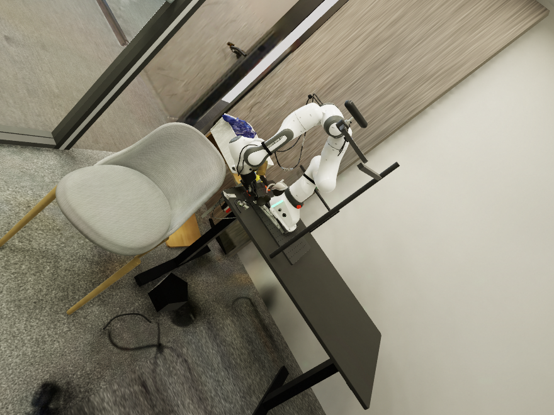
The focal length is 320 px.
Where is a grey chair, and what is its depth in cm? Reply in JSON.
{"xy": [114, 221], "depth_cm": 130.7}
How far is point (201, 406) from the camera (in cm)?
162.3
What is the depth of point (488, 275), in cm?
195.6
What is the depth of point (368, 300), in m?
2.210
